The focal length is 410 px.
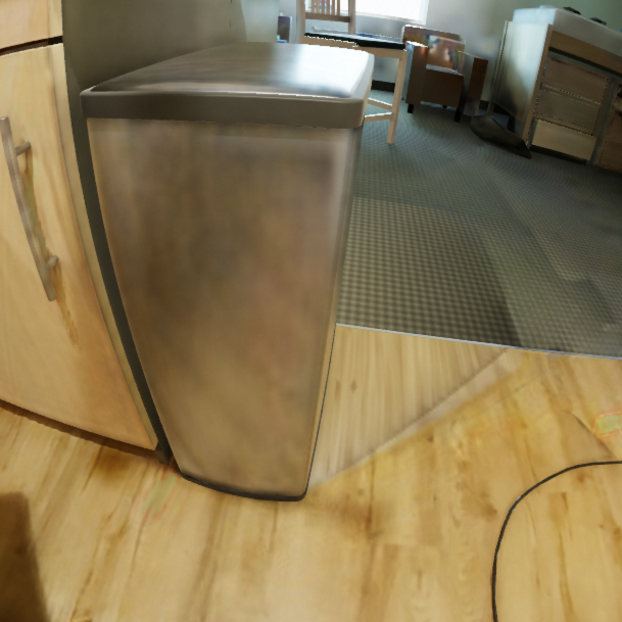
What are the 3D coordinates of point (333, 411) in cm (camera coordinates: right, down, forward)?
(4.6, 20.8, 83.2)

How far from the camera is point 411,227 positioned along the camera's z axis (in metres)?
1.465

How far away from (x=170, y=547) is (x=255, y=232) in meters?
0.562

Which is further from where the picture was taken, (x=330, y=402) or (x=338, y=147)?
(x=330, y=402)

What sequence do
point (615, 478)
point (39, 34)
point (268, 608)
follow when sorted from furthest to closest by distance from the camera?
point (615, 478)
point (268, 608)
point (39, 34)

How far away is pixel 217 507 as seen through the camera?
650 mm

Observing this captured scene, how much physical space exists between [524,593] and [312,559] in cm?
38.3

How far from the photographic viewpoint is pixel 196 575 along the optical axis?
21.67 inches

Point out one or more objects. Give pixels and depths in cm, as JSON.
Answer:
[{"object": "steel trash can", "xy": [238, 287], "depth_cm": 36.3}]

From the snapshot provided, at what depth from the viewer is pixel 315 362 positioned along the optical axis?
1.406 feet

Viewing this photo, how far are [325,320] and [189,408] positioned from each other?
239mm

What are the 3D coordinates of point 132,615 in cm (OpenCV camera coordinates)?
(-28.0, 48.4, 47.8)

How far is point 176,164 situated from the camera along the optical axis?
291 mm

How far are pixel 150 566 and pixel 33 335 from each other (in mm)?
409

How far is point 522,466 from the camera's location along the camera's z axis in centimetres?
73.5

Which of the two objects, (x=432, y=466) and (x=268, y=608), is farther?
(x=432, y=466)

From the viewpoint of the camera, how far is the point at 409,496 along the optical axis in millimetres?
689

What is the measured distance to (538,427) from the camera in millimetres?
810
